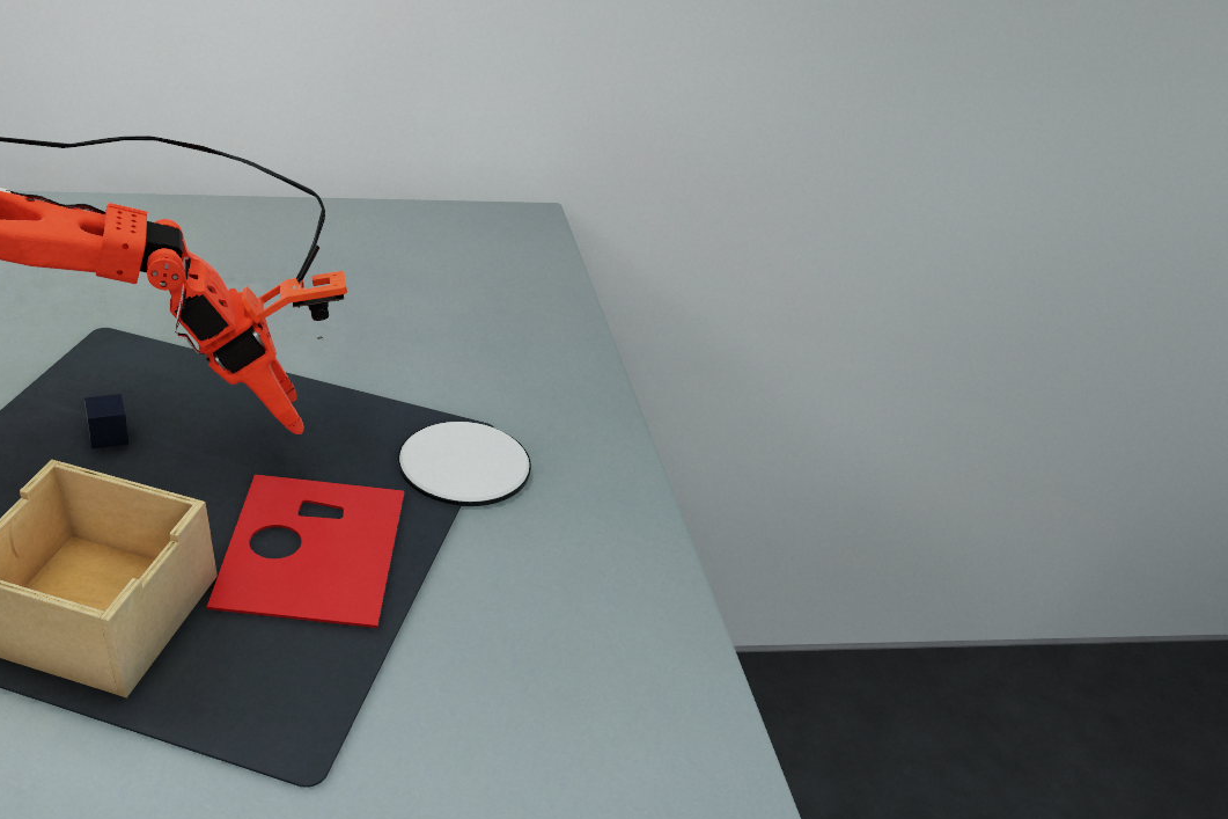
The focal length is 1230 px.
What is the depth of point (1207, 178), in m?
1.506
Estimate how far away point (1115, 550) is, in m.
1.894
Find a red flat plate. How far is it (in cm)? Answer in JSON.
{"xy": [343, 550], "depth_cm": 90.2}
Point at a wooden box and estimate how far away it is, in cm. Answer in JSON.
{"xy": [137, 553], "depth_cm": 87.6}
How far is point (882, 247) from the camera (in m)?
1.513
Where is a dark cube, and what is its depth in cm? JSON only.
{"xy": [101, 432], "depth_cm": 97.1}
